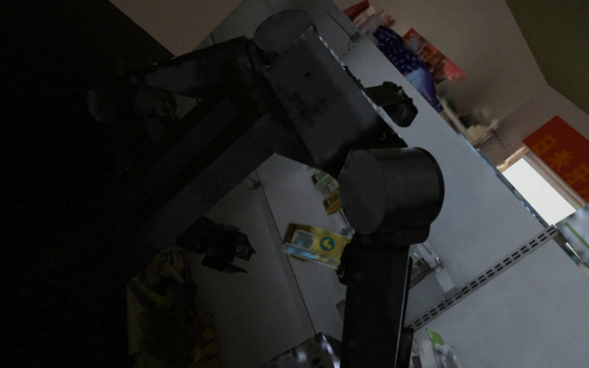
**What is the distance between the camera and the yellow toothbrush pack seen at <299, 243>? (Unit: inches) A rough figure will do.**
around 47 inches

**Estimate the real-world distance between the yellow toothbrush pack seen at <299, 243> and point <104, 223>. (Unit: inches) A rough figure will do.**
around 18 inches

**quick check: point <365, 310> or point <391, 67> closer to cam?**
point <365, 310>

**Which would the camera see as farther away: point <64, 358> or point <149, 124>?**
point <64, 358>

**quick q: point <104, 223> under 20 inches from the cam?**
no

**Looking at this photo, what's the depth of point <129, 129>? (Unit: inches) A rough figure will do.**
around 39 inches

